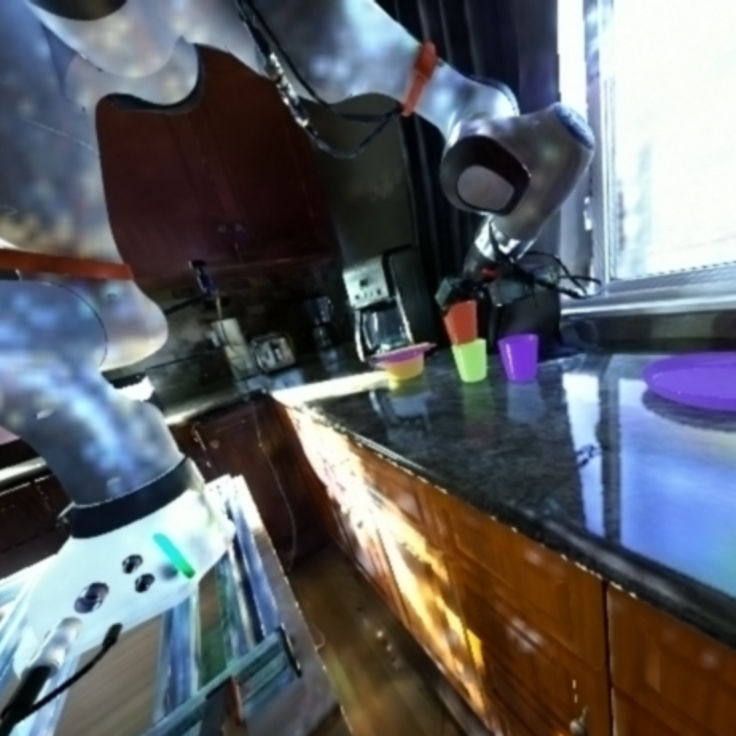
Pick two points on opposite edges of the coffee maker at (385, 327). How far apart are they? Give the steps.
Physical size: about 15.4 cm
Edge pixels: (357, 335), (404, 322)
Apparent size = sqrt((404 - 357)^2 + (335 - 322)^2) = 49 px
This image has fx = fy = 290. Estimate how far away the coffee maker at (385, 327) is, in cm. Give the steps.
Distance = focal length * physical size / apparent size = 290 * 15.4 / 49 = 91.1 cm
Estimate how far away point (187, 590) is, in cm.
36.1
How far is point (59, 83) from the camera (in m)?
0.267
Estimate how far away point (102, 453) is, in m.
0.327
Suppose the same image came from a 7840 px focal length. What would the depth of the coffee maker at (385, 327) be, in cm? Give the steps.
Distance = focal length * physical size / apparent size = 7840 * 15.4 / 49 = 2464.0 cm
